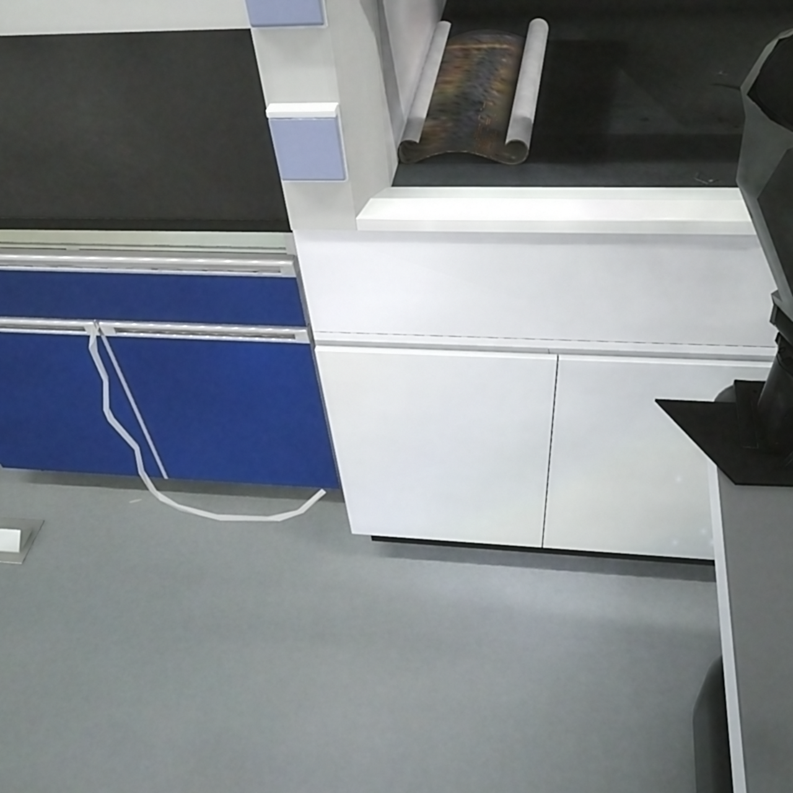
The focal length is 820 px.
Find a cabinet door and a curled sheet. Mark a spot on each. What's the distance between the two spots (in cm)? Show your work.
Cabinet door: pixel (485, 417), depth ~ 134.2 cm
Curled sheet: pixel (482, 116), depth ~ 122.0 cm
Offset in the image plane ~ 45.1 cm
Depth offset = 134.2 - 122.0 = 12.2 cm
Total distance = sqrt(offset in the image plane**2 + depth offset**2) = sqrt(45.1**2 + 12.2**2) = 46.7 cm
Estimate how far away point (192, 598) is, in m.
1.690
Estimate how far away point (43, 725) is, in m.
1.524
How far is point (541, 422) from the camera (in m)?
1.330
